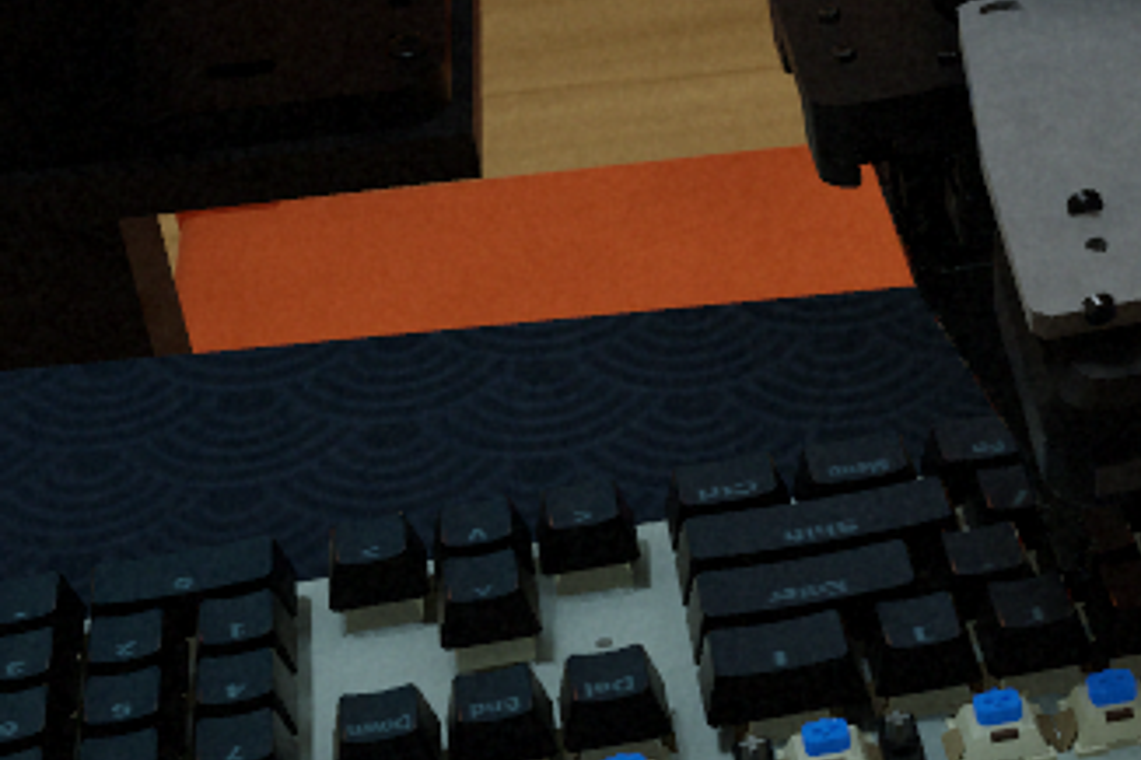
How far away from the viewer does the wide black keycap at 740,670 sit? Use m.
0.577 m
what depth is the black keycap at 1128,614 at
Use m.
0.581 m
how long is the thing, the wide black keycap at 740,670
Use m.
0.028 m
